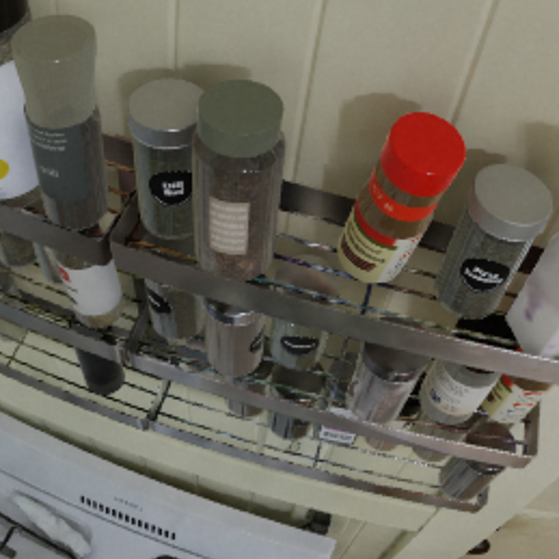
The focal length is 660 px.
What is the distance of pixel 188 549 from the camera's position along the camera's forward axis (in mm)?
964

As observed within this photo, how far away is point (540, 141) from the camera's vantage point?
33.9cm

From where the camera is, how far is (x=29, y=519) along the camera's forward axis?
0.999 m

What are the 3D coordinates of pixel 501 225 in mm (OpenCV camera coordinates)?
(110, -25, 310)

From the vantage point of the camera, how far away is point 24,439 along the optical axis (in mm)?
954

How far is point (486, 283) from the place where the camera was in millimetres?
348

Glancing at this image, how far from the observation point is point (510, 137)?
1.127 feet

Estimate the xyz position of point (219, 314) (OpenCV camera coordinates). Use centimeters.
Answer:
(-3.9, 2.2, 41.7)

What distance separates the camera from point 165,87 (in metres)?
0.346

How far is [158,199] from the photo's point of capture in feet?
1.211

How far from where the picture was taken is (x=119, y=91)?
0.402m
